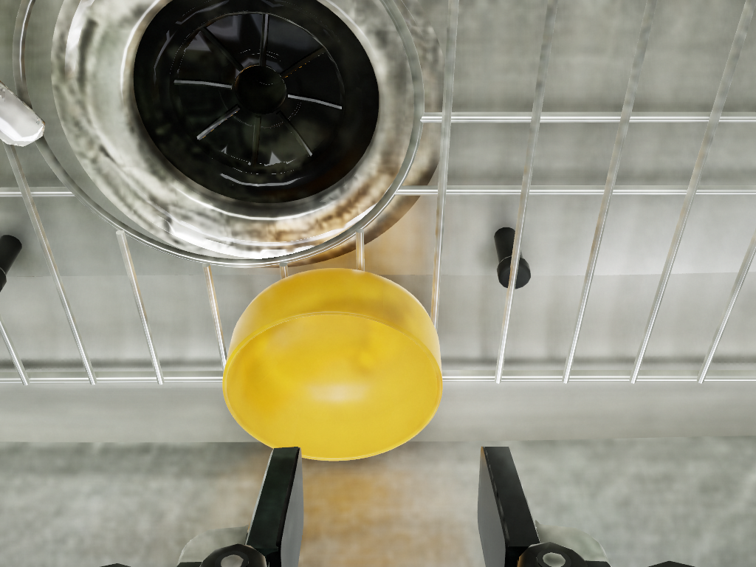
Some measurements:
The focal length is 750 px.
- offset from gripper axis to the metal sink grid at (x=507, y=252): Right: 1.7 inches; up: 1.0 inches
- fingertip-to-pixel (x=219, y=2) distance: 6.3 inches
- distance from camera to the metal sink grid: 10.6 inches
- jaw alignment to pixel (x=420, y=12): Right: 0.4 inches; up: 4.2 inches
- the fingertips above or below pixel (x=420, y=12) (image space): Below
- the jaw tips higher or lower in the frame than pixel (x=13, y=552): Higher
